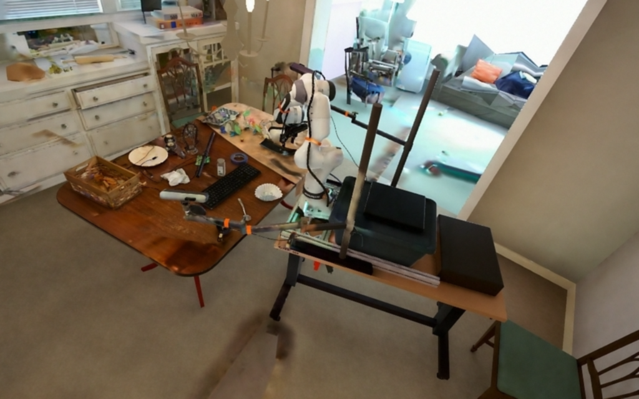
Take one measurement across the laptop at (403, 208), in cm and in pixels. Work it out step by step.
Physical span ≈ 29.9 cm
Opposite edges: (367, 198), (424, 214)
Span in pixels = sqrt((424 - 367)^2 + (214 - 198)^2) = 59 px
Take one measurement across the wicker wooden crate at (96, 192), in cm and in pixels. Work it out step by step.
Physical span ≈ 22.6 cm
Opposite edges: (93, 200), (111, 162)
Span in pixels = sqrt((111 - 93)^2 + (200 - 162)^2) = 42 px
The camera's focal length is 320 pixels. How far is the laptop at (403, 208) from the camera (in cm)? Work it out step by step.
Distance from the camera = focal length * physical span / span in pixels = 320 * 29.9 / 59 = 162.2 cm
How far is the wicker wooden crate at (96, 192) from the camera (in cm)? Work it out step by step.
Distance from the camera = focal length * physical span / span in pixels = 320 * 22.6 / 42 = 172.2 cm
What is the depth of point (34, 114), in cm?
242.0
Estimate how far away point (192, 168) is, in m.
2.025
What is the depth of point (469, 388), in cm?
202.2
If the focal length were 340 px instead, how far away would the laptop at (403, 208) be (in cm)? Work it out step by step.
Distance from the camera = focal length * physical span / span in pixels = 340 * 29.9 / 59 = 172.3 cm
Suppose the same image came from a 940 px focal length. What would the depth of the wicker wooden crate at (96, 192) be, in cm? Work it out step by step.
Distance from the camera = focal length * physical span / span in pixels = 940 * 22.6 / 42 = 505.8 cm
